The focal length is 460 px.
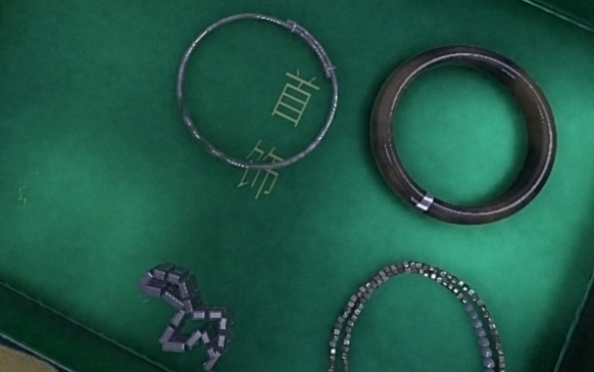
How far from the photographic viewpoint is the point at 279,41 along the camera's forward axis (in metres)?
0.198

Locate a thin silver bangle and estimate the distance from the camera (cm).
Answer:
(329, 65), 19.9 cm

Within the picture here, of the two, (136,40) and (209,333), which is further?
(136,40)

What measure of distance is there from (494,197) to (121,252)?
15.9 cm

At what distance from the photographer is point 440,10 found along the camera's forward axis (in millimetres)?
211

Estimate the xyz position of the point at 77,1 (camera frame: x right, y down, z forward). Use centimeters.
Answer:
(-9.8, -8.2, 18.2)

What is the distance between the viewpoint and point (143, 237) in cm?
19.0

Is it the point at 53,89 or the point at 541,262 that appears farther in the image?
the point at 541,262

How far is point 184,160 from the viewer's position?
7.56 inches

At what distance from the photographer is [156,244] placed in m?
0.191

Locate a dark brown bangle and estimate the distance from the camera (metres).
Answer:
(515, 79), 0.205 metres

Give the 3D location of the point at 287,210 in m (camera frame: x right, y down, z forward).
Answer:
(-0.007, 0.009, 0.200)

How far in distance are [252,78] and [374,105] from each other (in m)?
0.053

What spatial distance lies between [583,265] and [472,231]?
4.8 centimetres

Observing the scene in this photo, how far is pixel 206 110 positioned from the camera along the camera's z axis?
0.635 ft

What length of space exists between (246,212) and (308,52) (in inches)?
2.94

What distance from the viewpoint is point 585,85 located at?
0.731ft

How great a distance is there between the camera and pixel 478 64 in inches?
8.12

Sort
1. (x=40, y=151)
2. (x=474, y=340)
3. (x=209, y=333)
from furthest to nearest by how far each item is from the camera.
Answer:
1. (x=474, y=340)
2. (x=40, y=151)
3. (x=209, y=333)
